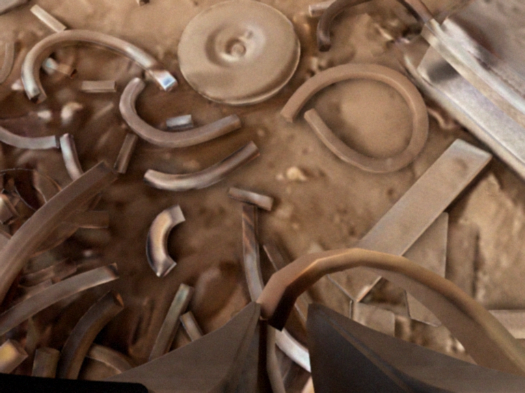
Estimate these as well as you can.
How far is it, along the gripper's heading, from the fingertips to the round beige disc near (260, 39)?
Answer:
about 24.7 centimetres
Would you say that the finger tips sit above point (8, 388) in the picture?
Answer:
yes
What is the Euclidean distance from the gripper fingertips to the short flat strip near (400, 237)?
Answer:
about 15.9 centimetres
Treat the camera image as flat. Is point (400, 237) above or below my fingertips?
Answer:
above
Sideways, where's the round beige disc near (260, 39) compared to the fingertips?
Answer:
left: 0.7 centimetres
